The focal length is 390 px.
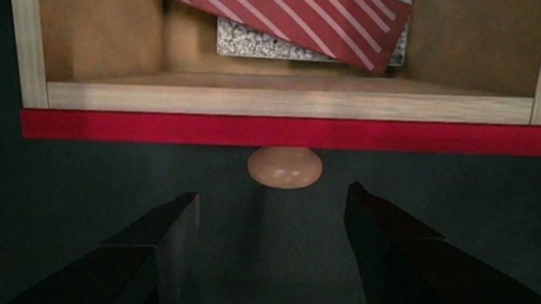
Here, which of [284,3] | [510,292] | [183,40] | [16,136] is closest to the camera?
[510,292]

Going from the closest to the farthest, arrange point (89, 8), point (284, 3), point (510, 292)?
point (510, 292) → point (89, 8) → point (284, 3)

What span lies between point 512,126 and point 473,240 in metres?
0.130

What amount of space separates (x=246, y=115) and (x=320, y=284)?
0.140 meters

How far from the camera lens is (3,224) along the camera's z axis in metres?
0.194

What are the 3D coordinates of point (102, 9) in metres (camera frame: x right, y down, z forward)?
(-0.045, -0.038, 0.104)

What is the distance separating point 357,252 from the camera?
118 mm

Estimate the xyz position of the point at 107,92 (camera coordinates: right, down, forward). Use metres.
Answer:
(-0.034, -0.012, 0.081)

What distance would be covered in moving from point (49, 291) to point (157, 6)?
0.365ft

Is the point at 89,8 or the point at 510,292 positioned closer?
the point at 510,292

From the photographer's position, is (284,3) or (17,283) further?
(17,283)

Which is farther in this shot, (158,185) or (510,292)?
(158,185)

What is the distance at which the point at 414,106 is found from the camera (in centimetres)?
8.0

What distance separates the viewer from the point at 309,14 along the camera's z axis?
0.127 meters

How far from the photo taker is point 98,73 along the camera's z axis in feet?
0.340

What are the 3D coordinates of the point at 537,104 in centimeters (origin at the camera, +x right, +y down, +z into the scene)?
(5.5, -1.0, 7.9)

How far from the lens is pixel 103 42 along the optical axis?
0.105 metres

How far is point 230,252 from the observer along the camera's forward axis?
194 millimetres

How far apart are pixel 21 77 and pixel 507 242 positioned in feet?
0.682

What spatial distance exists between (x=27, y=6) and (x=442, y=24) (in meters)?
0.115

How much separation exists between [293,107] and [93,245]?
15.8cm

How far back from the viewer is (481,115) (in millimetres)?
80

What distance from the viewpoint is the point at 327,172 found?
18.4cm
